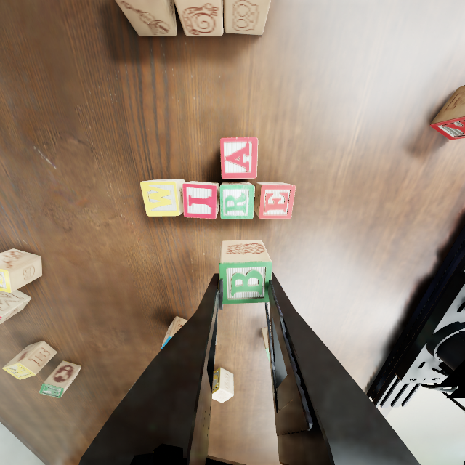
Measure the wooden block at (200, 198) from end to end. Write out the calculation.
Physical size ≈ 3.2 cm
Edges: (199, 217), (201, 181)
Size in pixels = √((201 - 199)² + (217 - 181)²) = 36 px
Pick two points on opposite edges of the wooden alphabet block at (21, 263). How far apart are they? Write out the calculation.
Physical size ≈ 4.1 cm
Edges: (21, 250), (21, 287)
Size in pixels = 287 - 250 = 37 px
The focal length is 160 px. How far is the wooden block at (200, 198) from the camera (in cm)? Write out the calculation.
Distance = focal length × physical size / size in pixels = 160 × 3.2 / 36 = 14.2 cm
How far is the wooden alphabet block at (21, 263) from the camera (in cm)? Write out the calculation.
Distance = focal length × physical size / size in pixels = 160 × 4.1 / 37 = 17.7 cm
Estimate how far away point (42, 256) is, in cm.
18.6
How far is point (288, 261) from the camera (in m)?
0.20
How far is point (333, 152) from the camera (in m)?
0.15
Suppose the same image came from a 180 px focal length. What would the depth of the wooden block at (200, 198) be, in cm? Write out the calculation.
Distance = focal length × physical size / size in pixels = 180 × 3.2 / 36 = 16.0 cm
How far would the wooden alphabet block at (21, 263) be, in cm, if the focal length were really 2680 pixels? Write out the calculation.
Distance = focal length × physical size / size in pixels = 2680 × 4.1 / 37 = 297.0 cm
